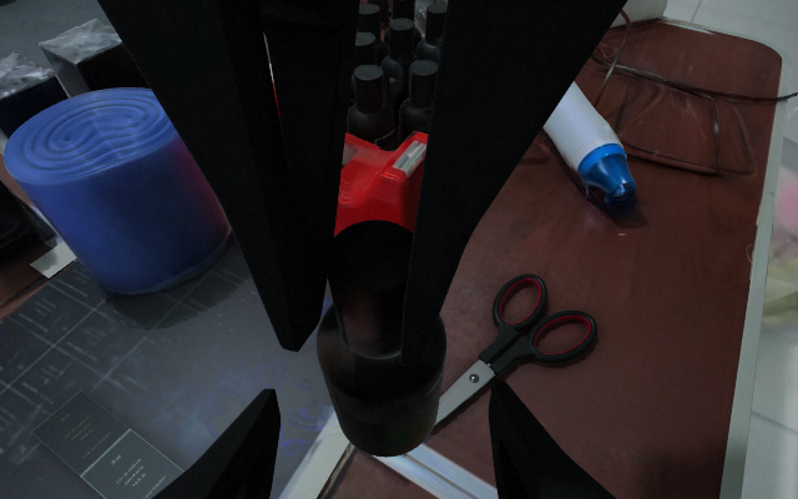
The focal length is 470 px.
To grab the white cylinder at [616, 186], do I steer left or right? right
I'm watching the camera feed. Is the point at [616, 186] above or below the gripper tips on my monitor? above
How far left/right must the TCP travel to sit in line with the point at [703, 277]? 0.213 meters to the right
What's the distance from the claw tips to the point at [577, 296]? about 0.220 meters
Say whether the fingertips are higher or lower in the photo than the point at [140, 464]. higher
